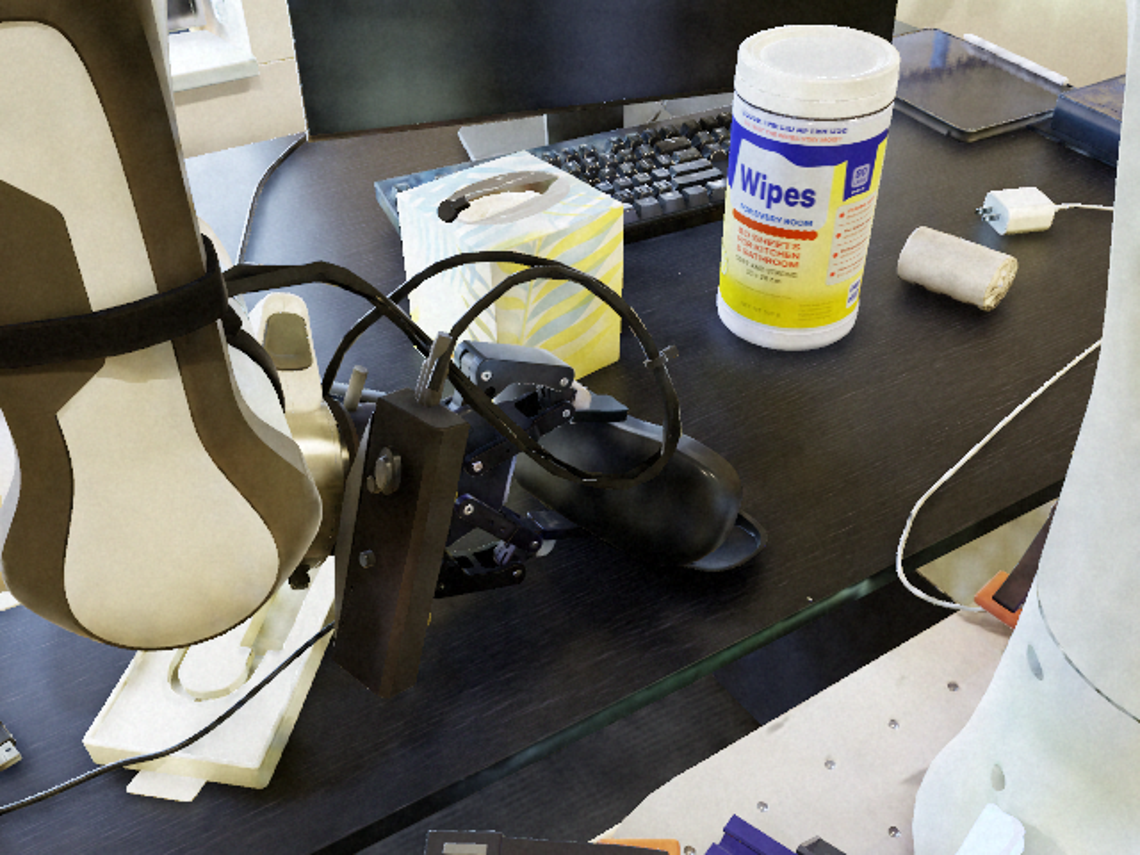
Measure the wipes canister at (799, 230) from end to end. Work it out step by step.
Actual span: about 23.0 cm
Edges: (786, 350), (822, 25)
Span in pixels = sqrt((822 - 786)^2 + (350 - 25)^2) = 327 px
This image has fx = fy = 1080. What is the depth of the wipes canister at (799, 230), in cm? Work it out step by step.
Depth = focal length * actual span / span in pixels = 1080 * 23.0 / 327 = 76.0 cm
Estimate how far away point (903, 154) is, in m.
1.081
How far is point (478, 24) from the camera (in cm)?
88.8
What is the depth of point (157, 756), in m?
0.523
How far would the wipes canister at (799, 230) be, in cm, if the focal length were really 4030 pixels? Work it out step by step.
Depth = focal length * actual span / span in pixels = 4030 * 23.0 / 327 = 283.5 cm
